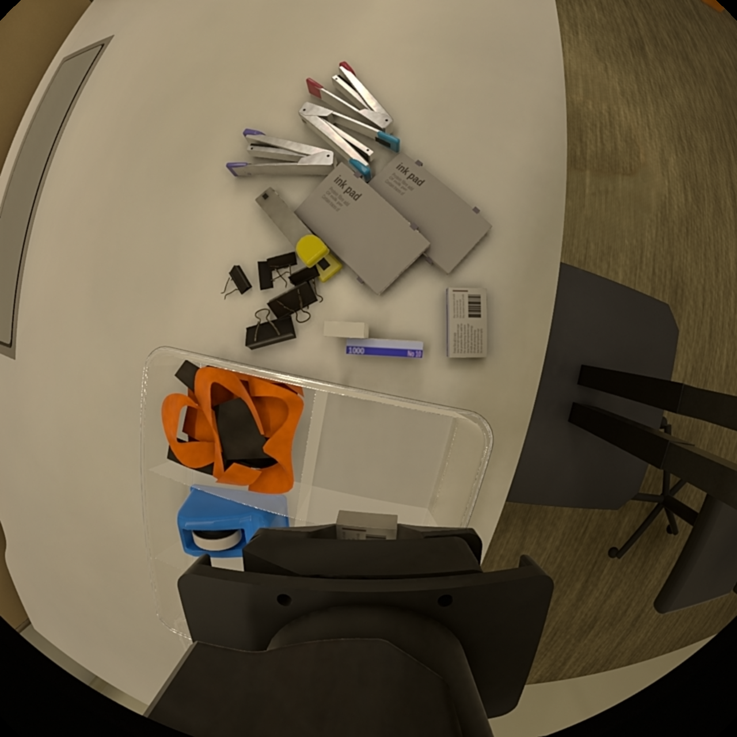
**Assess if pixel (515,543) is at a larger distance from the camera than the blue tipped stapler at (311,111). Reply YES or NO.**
YES

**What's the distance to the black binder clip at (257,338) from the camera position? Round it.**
0.27 m

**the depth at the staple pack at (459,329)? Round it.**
0.26 m

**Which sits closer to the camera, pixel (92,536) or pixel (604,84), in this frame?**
pixel (92,536)

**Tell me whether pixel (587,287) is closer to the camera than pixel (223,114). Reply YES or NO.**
NO

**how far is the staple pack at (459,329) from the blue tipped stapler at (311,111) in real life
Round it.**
0.22 m

